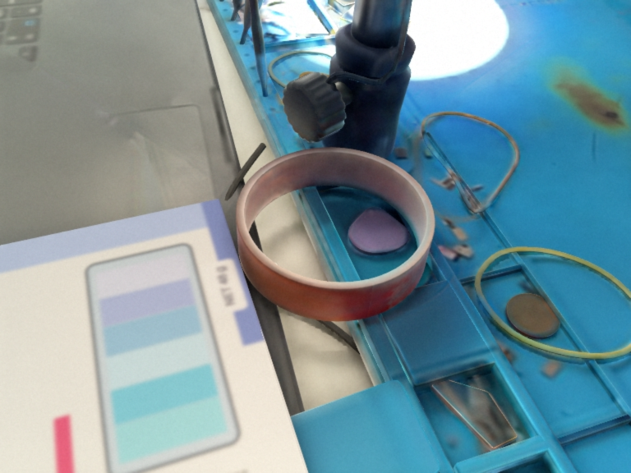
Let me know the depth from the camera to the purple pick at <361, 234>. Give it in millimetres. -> That's 284 millimeters.
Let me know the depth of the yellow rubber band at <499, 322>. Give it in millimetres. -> That's 252 millimeters.
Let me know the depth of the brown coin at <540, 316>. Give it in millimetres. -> That's 258 millimeters.
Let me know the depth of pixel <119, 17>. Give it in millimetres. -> That's 414 millimeters.
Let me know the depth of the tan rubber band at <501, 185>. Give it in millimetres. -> That's 313 millimeters.
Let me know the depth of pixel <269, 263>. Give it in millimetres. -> That's 237 millimeters.
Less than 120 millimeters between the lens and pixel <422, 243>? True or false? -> False
